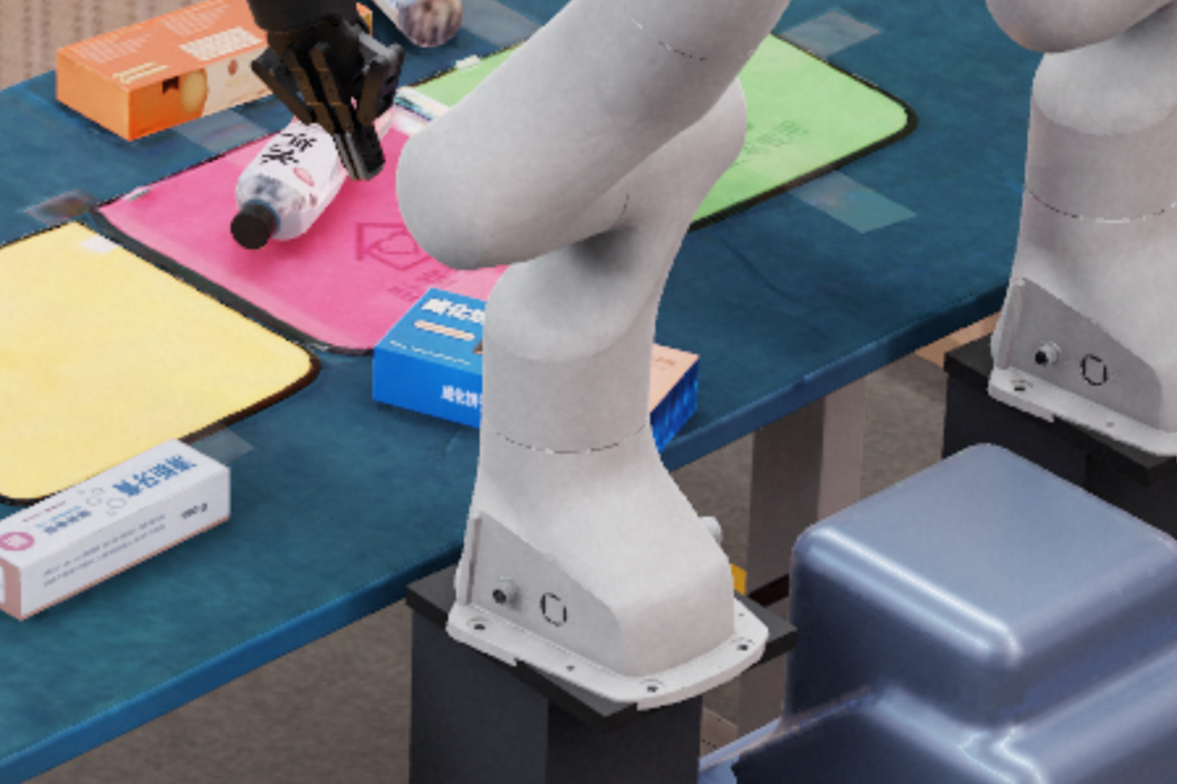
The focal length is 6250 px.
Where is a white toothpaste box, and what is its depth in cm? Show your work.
Position in the image: (40, 575)
Opposite edges: (75, 485), (118, 571)
Span in the image = sqrt((118 - 75)**2 + (571 - 485)**2) = 96 px
Real span ~ 6.8 cm
Distance = focal length * real span / span in the image = 6250 * 6.8 / 96 = 442.7 cm
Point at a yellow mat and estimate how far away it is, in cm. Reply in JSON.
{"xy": [108, 336], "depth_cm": 447.9}
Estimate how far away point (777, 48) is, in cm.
486.5
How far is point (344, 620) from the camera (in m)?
4.21
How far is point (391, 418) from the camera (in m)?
4.39
